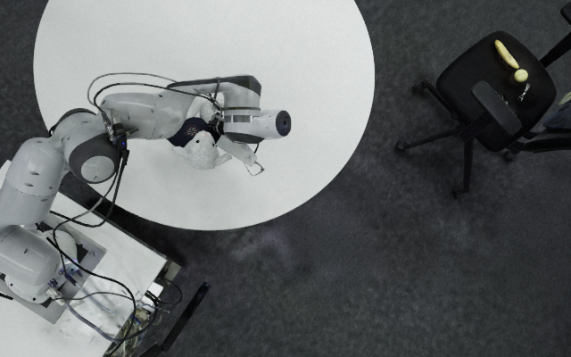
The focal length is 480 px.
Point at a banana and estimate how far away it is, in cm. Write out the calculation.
Location: (507, 56)
Endpoints: (495, 41), (516, 68)
Size in the image = √((516 − 495)² + (68 − 41)²) = 34 px
Actual size ≈ 15.0 cm
Depth = focal length × actual size / size in the image = 480 × 15.0 / 34 = 211.8 cm
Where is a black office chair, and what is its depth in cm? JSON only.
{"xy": [474, 70], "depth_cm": 208.2}
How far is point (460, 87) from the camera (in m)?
2.058
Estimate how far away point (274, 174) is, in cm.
166.3
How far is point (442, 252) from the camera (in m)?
2.463
